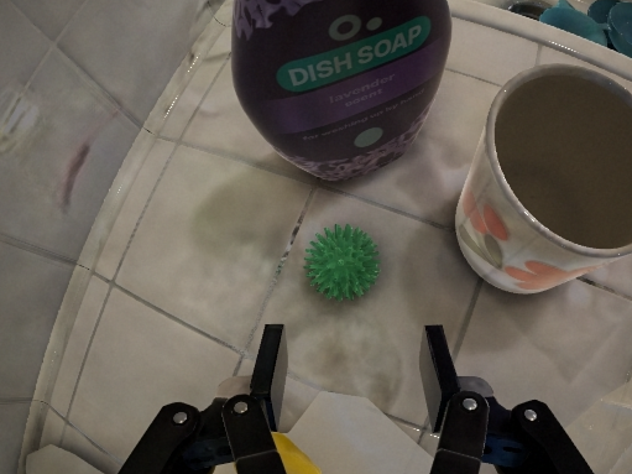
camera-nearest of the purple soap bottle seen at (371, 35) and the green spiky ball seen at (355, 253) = the purple soap bottle
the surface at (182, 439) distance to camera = 10.2 centimeters
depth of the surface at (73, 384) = 24.8 centimeters
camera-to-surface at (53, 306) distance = 24.7 centimeters
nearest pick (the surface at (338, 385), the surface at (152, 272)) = the surface at (338, 385)
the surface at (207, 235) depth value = 25.6 centimeters
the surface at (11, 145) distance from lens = 18.2 centimeters
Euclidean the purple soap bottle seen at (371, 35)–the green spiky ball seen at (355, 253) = 10.4 centimeters
